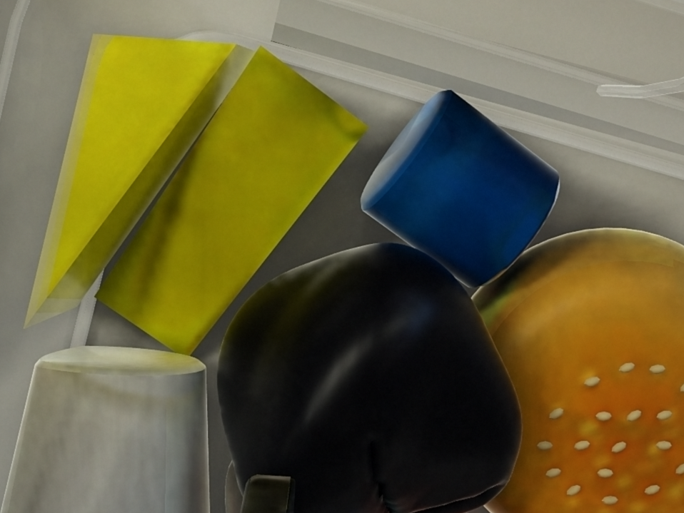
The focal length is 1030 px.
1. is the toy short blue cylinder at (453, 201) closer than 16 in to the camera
yes
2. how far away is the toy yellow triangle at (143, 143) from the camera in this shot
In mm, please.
The toy yellow triangle at (143, 143) sits about 191 mm away.
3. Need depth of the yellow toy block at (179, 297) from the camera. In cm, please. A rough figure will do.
22 cm from the camera.
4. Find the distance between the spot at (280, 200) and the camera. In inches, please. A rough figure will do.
8 in from the camera.
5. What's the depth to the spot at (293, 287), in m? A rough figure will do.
Around 0.19 m.
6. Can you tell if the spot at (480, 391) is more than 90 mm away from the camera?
yes
